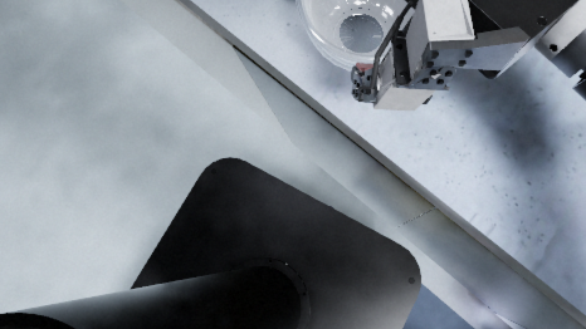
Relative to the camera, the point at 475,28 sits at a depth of 19.8 cm.
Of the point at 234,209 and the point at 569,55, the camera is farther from the point at 234,209.
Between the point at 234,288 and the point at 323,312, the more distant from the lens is the point at 323,312.
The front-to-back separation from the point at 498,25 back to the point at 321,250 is 57.6 cm.
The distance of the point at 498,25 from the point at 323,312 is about 66.4 cm.
